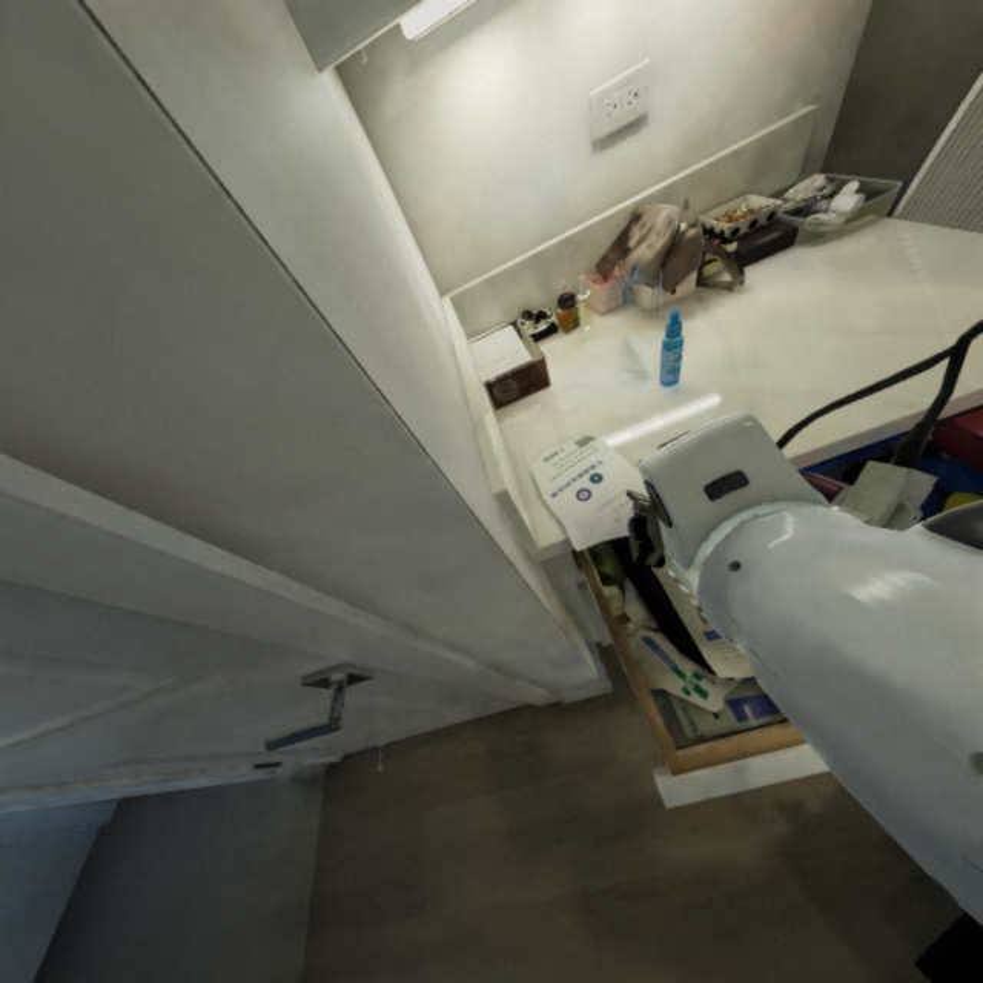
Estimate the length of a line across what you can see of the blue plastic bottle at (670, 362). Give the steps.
Real size ≈ 10.0 cm
Edge pixels: (669, 386), (673, 327)
Apparent size = sqrt((673 - 669)^2 + (386 - 327)^2) = 59 px
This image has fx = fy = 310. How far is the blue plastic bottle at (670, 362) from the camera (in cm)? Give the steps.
Distance = focal length * real size / apparent size = 310 * 10.0 / 59 = 52.5 cm
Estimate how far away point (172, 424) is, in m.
0.141
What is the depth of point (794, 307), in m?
0.548
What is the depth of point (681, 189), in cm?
68.3
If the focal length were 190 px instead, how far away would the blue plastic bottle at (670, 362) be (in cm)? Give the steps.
Distance = focal length * real size / apparent size = 190 * 10.0 / 59 = 32.2 cm
